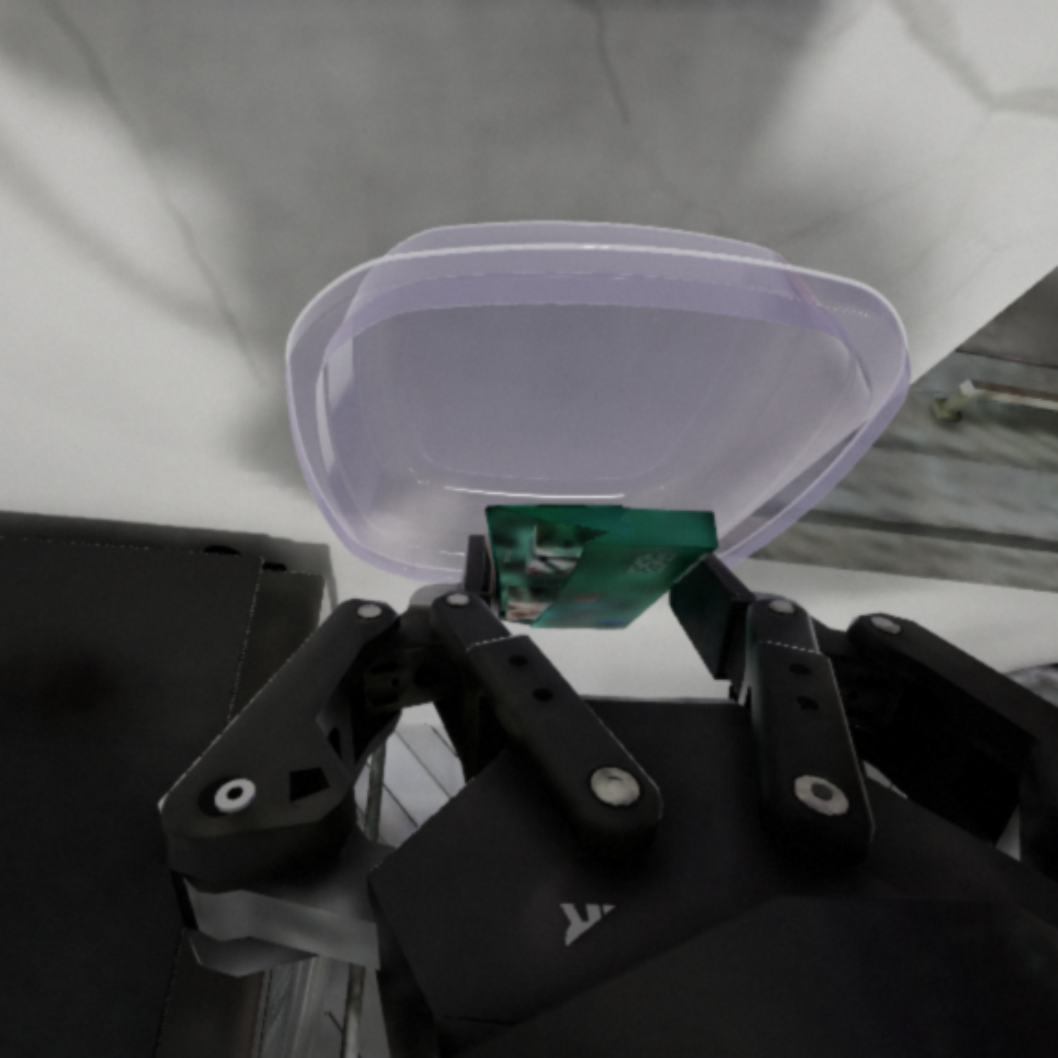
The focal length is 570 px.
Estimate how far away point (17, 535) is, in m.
0.334
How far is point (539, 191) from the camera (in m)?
0.147
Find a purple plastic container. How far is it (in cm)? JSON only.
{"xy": [788, 406], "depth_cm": 18.7}
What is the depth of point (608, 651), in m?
0.503
